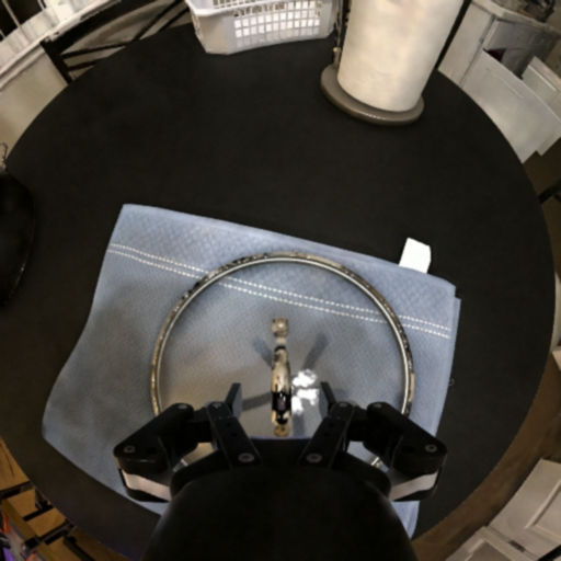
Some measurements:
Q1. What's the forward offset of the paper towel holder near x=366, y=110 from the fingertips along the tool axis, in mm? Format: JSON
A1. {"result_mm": 134}

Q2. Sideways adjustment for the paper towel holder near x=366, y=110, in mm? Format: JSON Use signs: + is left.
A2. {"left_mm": -120}

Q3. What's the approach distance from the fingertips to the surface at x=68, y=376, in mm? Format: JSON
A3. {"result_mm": 47}

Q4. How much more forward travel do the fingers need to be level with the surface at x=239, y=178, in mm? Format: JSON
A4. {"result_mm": 118}

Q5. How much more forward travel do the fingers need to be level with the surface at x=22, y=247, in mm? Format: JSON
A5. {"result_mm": 78}

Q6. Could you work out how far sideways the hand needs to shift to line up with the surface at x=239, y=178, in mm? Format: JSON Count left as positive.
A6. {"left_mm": 48}

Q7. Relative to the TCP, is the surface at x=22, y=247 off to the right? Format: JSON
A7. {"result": false}

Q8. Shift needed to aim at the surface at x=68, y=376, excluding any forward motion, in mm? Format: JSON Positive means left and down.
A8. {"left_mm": 241, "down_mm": 28}

